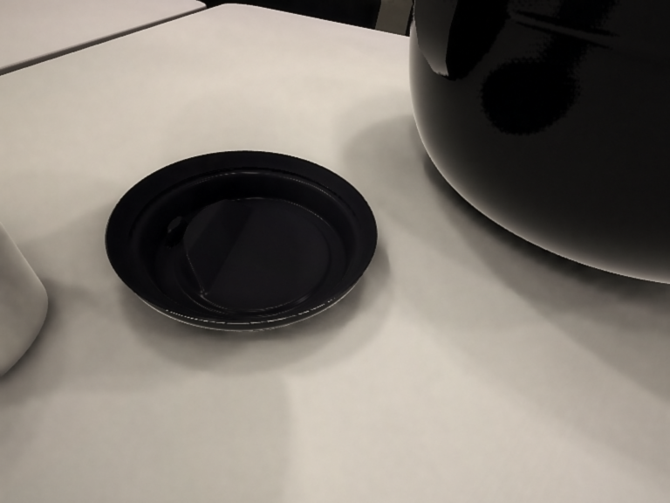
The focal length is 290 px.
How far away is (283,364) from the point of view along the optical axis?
82 mm

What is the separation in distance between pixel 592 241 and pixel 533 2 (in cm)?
7.4

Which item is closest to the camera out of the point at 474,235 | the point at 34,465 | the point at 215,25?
the point at 34,465

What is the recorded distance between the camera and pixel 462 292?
4.40 inches

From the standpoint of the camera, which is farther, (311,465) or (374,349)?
(374,349)

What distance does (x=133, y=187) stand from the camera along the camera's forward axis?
0.096 metres

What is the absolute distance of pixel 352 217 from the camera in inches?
4.48

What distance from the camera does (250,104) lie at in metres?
0.207

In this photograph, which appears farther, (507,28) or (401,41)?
(401,41)

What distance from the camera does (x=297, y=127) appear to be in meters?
0.192

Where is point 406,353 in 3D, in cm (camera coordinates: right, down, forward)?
(2.2, 3.2, 9.1)

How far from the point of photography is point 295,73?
10.69 inches

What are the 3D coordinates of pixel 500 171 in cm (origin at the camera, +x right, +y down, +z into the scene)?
(5.8, -2.8, 10.3)

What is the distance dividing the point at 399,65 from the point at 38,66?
335 millimetres

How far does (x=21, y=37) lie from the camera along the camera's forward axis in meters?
0.235

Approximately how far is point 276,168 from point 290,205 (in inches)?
0.68

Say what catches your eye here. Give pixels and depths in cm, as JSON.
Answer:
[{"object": "black cup lid", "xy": [195, 223], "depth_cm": 10.2}]

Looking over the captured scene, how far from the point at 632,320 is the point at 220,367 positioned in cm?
15.3
